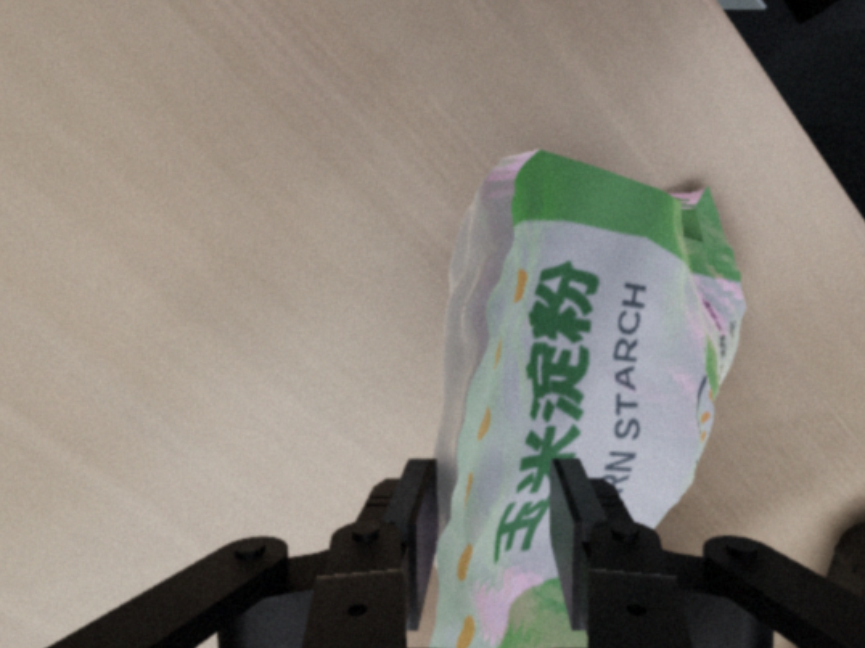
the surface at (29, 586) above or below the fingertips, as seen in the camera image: below
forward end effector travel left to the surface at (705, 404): 0.062 m
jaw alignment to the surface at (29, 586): 0.228 m left / 0.106 m down
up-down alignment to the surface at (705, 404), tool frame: 0.008 m up
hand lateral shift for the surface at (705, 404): 0.071 m right
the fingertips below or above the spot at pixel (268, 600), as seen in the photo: above
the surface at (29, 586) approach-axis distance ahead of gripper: 0.144 m
